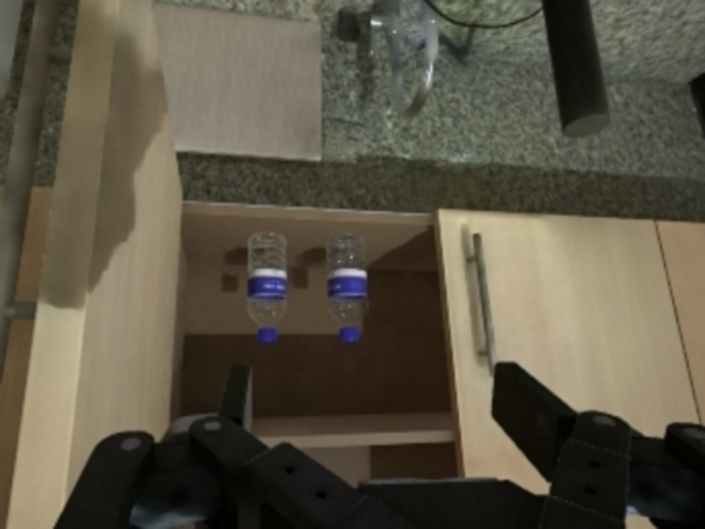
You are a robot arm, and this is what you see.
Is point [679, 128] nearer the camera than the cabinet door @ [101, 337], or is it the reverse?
The cabinet door @ [101, 337]
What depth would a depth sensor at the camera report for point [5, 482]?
17.8 in
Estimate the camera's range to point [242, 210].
25.3 in
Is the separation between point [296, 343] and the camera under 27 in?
No
